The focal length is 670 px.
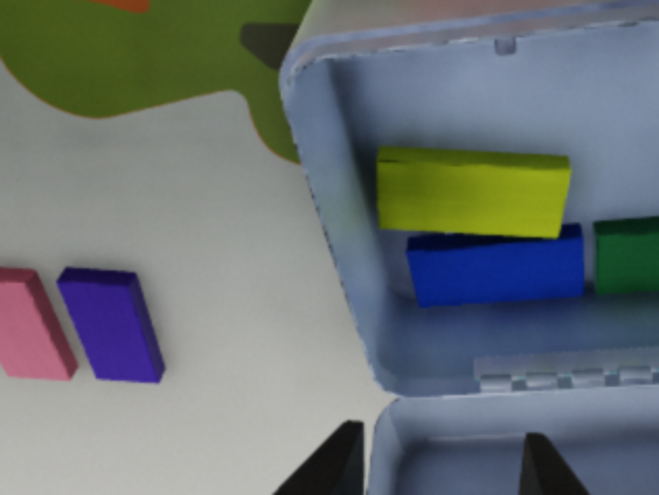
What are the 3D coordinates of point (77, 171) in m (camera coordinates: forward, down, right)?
(0.187, -0.020, -0.063)

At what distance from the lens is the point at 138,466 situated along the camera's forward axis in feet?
0.932

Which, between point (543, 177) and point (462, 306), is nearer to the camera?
point (543, 177)

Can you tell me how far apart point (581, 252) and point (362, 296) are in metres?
0.055

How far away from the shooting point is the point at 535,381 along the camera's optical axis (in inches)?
5.99

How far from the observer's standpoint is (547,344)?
0.164 meters

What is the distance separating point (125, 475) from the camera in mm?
290

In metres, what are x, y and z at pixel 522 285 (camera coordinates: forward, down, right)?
(0.171, 0.010, 0.051)

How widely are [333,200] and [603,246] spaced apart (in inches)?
2.71

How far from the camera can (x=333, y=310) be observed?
207 millimetres

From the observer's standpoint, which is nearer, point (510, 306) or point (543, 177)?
point (543, 177)

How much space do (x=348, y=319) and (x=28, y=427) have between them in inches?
5.51

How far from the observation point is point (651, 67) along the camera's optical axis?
133 millimetres

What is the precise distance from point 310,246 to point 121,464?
0.147 meters

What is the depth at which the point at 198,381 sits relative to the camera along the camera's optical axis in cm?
24.0

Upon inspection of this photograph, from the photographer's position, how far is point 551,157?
5.90 inches
